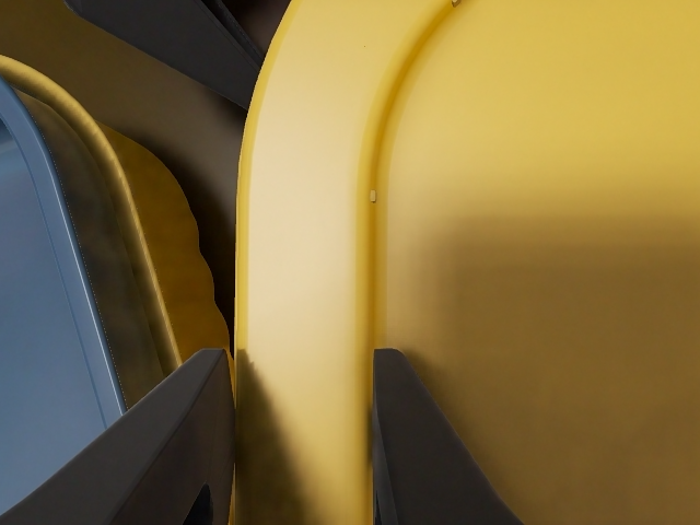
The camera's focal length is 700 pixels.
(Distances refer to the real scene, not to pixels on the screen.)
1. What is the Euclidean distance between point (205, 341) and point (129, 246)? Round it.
4cm
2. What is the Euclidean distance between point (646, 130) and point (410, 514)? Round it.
6cm
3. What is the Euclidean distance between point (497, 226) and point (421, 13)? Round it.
3cm
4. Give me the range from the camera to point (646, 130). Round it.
9cm
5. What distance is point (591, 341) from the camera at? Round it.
9cm
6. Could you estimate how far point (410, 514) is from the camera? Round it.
5cm
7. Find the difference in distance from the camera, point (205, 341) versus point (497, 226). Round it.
10cm
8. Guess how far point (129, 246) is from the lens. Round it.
15cm
